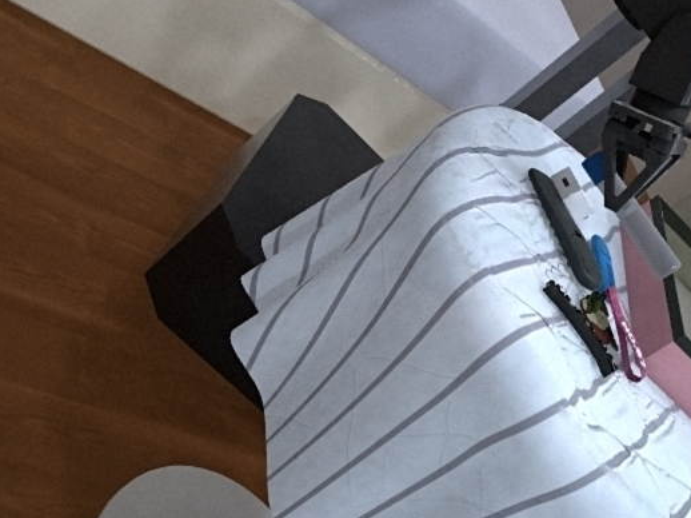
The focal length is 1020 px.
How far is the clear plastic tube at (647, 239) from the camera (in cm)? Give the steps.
Real span ~ 7.8 cm
Opposite edges: (624, 207), (671, 273)
Apparent span = sqrt((671 - 624)**2 + (273 - 207)**2) = 81 px
Depth = focal length * real span / apparent span = 1020 * 7.8 / 81 = 98.2 cm
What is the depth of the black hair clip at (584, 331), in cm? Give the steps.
Real span ~ 10.0 cm
Opposite edges: (549, 281), (612, 372)
Apparent span = sqrt((612 - 549)**2 + (372 - 281)**2) = 111 px
Depth = focal length * real span / apparent span = 1020 * 10.0 / 111 = 91.9 cm
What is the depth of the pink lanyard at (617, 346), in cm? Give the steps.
Real span ~ 9.4 cm
Opposite edges: (594, 291), (632, 381)
Apparent span = sqrt((632 - 594)**2 + (381 - 291)**2) = 98 px
Depth = focal length * real span / apparent span = 1020 * 9.4 / 98 = 97.8 cm
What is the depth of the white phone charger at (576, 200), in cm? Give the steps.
Real span ~ 6.2 cm
Opposite edges: (559, 170), (586, 218)
Apparent span = sqrt((586 - 559)**2 + (218 - 170)**2) = 55 px
Depth = focal length * real span / apparent span = 1020 * 6.2 / 55 = 115.0 cm
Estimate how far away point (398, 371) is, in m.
0.905
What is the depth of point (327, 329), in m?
0.987
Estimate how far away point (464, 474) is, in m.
0.861
